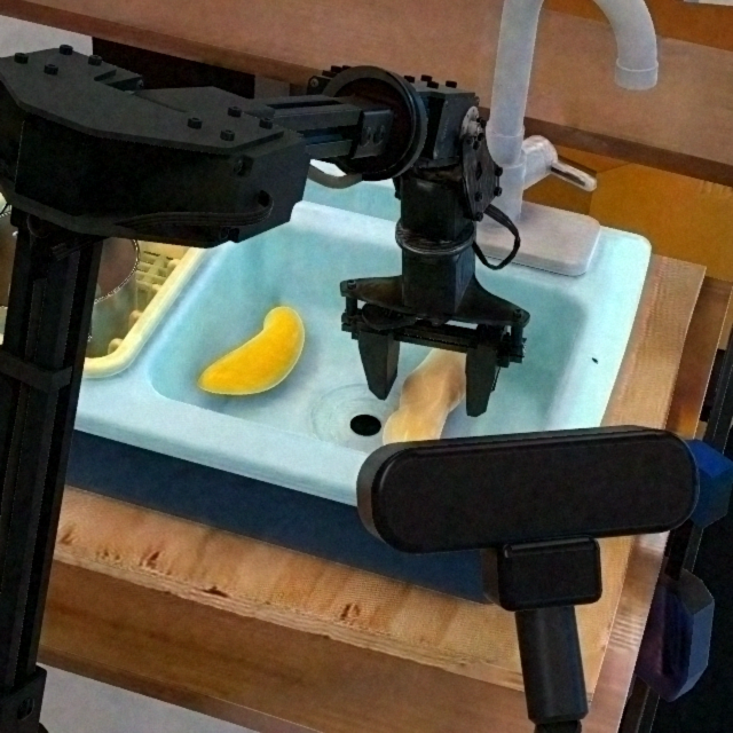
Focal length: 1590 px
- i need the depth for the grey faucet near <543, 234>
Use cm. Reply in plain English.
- It's 91.1 centimeters away.
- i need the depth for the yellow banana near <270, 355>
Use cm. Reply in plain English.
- It's 87.3 centimeters away.
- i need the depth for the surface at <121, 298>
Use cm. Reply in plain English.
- It's 83.6 centimeters away.
